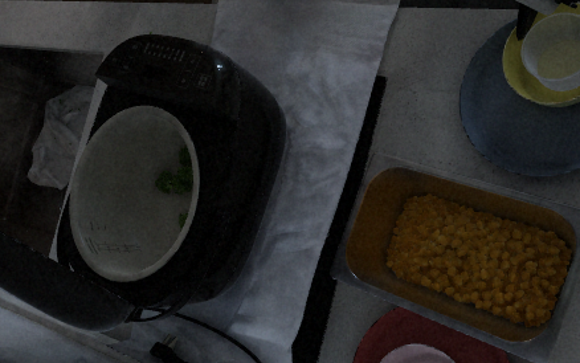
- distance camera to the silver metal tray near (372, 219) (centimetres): 74.7
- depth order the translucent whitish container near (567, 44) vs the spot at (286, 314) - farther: spot at (286, 314)
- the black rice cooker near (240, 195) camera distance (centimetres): 79.5
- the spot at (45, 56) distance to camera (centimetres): 136.3
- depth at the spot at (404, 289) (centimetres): 71.7
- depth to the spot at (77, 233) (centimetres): 85.6
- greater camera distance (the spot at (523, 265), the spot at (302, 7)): spot at (302, 7)
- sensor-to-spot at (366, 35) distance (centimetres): 88.5
